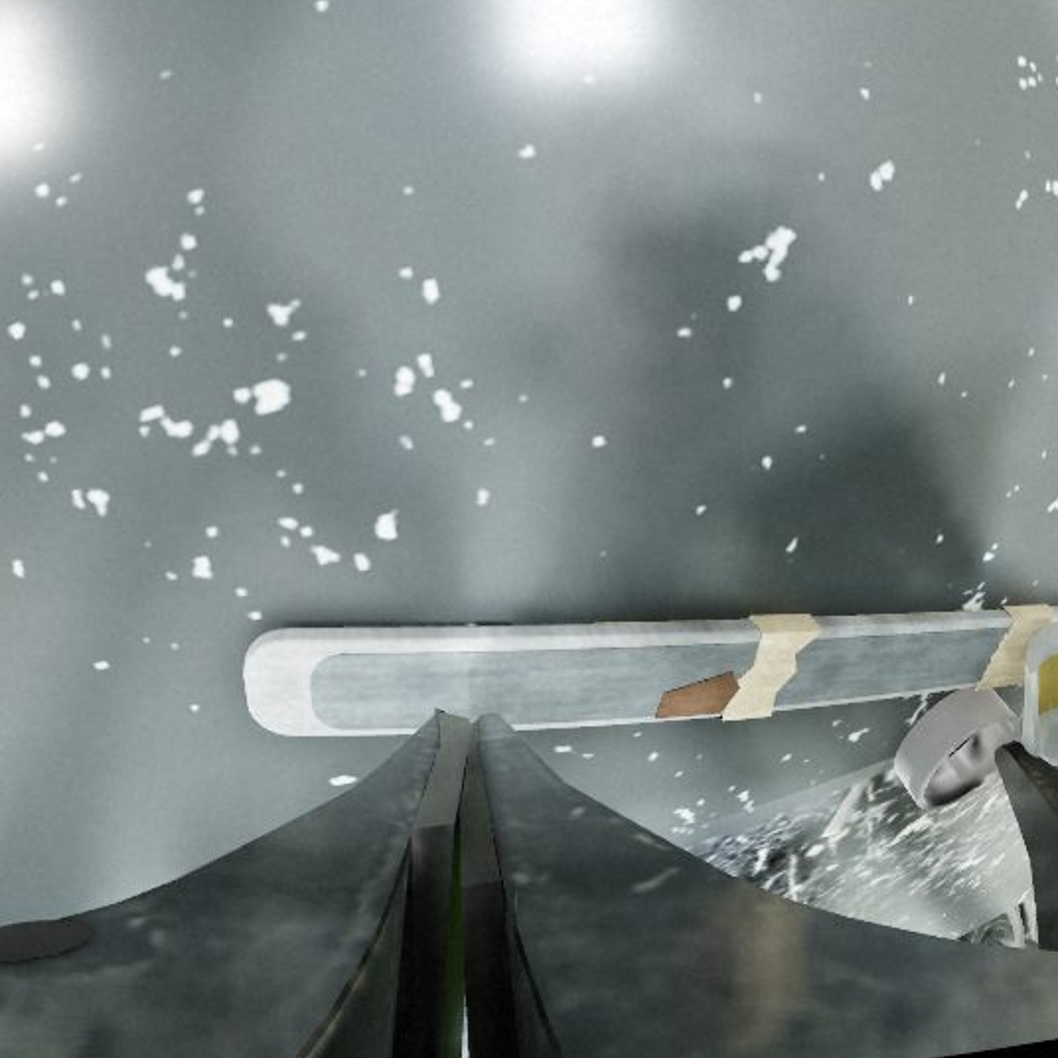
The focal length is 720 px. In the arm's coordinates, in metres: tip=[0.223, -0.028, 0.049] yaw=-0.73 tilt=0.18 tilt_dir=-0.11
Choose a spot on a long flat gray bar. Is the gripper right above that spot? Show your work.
Long flat gray bar: pixel (330, 668)
Where the gripper would land: (451, 648)
Gap right in the picture ≈ -0.018 m
Gap up in the picture ≈ -0.001 m
Picture right, in the arm's axes = (cos(yaw), sin(yaw)) = (cos(-0.73), sin(-0.73)) = (0.745, -0.667)
Picture up, in the arm's axes = (-sin(yaw), cos(yaw)) = (0.667, 0.745)
Move = gap right × picture right + gap up × picture up = -0.018 × (0.745, -0.667) + (-0.001) × (0.667, 0.745) = (-0.014, 0.011) m
Target = tip + move = (0.223, -0.028) + (-0.014, 0.011) = (0.209, -0.017) m
Distance to move = √((-0.014)² + 0.011²) = 0.018 m
Lined up (within 0.02 m)? 0.018 < 0.02, so yes
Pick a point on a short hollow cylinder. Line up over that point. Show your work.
Short hollow cylinder: pixel (1049, 721)
Where the gripper would land: (451, 648)
Gap right in the picture ≈ 0.144 m
Gap up in the picture ≈ -0.036 m
Picture right, in the arm's axes = (cos(yaw), sin(yaw)) = (cos(-0.73), sin(-0.73)) = (0.745, -0.667)
Picture up, in the arm's axes = (-sin(yaw), cos(yaw)) = (0.667, 0.745)
Move = gap right × picture right + gap up × picture up = 0.144 × (0.745, -0.667) + (-0.036) × (0.667, 0.745) = (0.083, -0.123) m
Target = tip + move = (0.223, -0.028) + (0.083, -0.123) = (0.306, -0.151) m
Distance to move = √(0.083² + (-0.123)²) = 0.148 m
Lined up already (within 0.02 m)? 0.148 ≥ 0.02, so no
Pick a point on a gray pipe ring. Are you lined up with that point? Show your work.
Gray pipe ring: pixel (966, 715)
Where the gripper would land: (451, 648)
Gap right in the picture ≈ 0.118 m
Gap up in the picture ≈ -0.036 m
Picture right, in the arm's axes = (cos(yaw), sin(yaw)) = (cos(-0.73), sin(-0.73)) = (0.745, -0.667)
Picture up, in the arm's axes = (-sin(yaw), cos(yaw)) = (0.667, 0.745)
Move = gap right × picture right + gap up × picture up = 0.118 × (0.745, -0.667) + (-0.036) × (0.667, 0.745) = (0.064, -0.106) m
Target = tip + move = (0.223, -0.028) + (0.064, -0.106) = (0.287, -0.134) m
Distance to move = √(0.064² + (-0.106)²) = 0.124 m
Lined up (within 0.02 m)? 0.124 ≥ 0.02, so no
